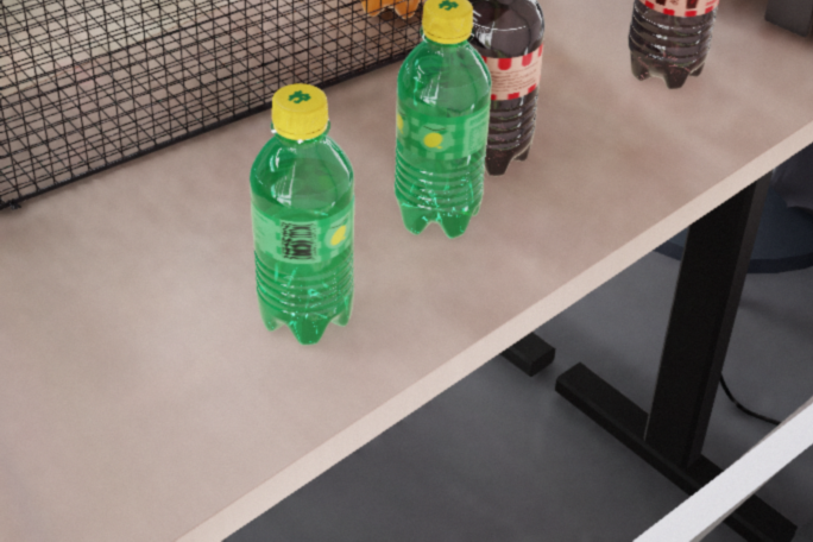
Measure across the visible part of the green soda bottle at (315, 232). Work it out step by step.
Real size ≈ 5.7 cm
Edge pixels: (253, 232), (353, 232)
Size in pixels = 353 − 253 = 100 px
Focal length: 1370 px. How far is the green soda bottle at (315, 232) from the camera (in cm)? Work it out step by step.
Depth = focal length × real size / size in pixels = 1370 × 5.7 / 100 = 78.1 cm
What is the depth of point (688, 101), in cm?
103.2
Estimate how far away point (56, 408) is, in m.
0.77
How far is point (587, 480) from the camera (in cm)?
175.2
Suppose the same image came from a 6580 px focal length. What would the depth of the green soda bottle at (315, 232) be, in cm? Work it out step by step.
Depth = focal length × real size / size in pixels = 6580 × 5.7 / 100 = 375.1 cm
